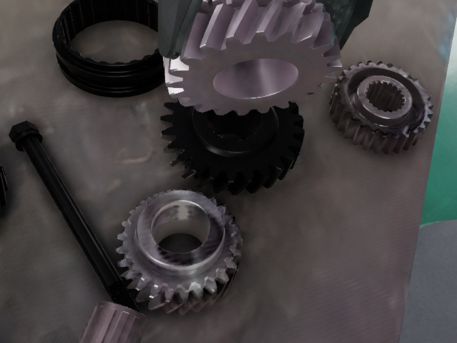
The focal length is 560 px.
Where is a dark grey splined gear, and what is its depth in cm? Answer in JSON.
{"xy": [392, 93], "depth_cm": 32.5}
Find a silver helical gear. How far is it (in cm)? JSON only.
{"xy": [212, 266], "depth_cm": 23.2}
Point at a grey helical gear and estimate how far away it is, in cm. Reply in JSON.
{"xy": [255, 32], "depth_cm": 16.3}
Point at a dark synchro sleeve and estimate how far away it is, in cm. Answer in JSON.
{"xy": [106, 83], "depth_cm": 29.6}
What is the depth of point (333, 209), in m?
0.284
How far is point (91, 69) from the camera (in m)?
0.288
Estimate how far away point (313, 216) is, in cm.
28.0
